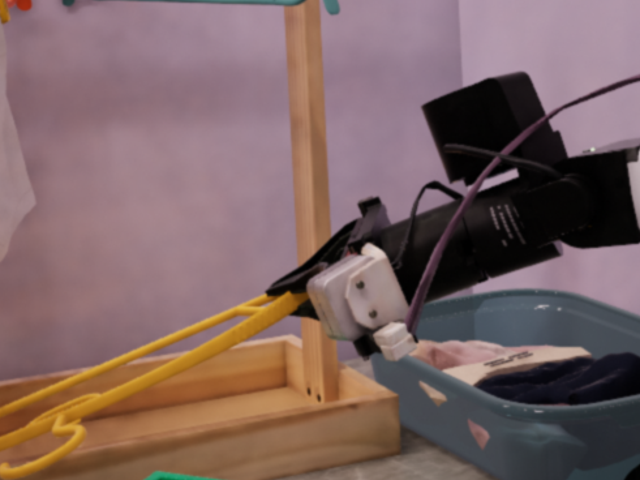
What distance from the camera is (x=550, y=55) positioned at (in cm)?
169.4

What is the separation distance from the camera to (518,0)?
1.731 meters

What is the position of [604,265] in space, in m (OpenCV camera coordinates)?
(0.273, 0.024, 1.664)

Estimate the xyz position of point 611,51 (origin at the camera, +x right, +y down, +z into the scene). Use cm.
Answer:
(27.1, -17.5, 160.6)

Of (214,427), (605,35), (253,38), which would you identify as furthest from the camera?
(253,38)

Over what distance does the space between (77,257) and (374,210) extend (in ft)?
1.926

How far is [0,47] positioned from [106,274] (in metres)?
0.286

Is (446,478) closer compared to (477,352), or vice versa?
(446,478)

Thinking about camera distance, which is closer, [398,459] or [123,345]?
[398,459]

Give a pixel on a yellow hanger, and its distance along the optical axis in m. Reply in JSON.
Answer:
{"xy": [60, 427], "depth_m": 1.114}

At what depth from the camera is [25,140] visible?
1640 millimetres

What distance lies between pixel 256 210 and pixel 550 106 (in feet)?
1.029

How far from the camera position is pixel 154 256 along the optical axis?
171.5 cm

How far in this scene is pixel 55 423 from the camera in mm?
1130

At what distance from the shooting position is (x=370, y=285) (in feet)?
3.447

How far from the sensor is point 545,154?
1.098 metres

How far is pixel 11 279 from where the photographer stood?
5.422ft

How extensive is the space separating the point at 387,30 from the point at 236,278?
0.990ft
